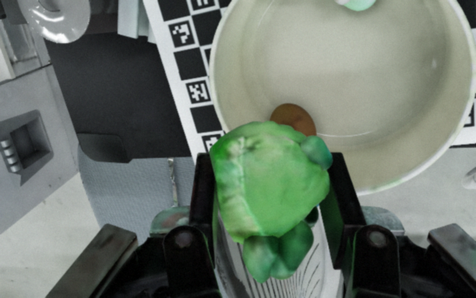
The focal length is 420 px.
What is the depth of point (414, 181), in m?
1.168
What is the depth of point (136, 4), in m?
0.280
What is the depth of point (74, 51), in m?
0.371
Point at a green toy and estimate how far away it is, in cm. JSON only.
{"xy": [269, 213], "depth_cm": 13.8}
